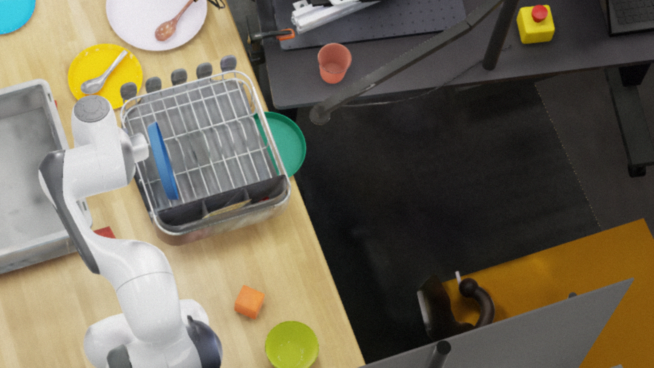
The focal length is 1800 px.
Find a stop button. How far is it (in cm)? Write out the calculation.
Location: (528, 19)
Opposite edges: (518, 26), (553, 21)
Size in the image = √((553 − 518)² + (26 − 21)²) = 35 px
True size ≈ 8.4 cm
Distance = focal length × true size ÷ size in the image = 1800 × 8.4 ÷ 35 = 432.0 cm
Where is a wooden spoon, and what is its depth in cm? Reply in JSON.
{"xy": [169, 29], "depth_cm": 436.1}
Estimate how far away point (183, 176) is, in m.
4.17
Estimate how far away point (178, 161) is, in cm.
418.3
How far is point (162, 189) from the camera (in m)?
4.15
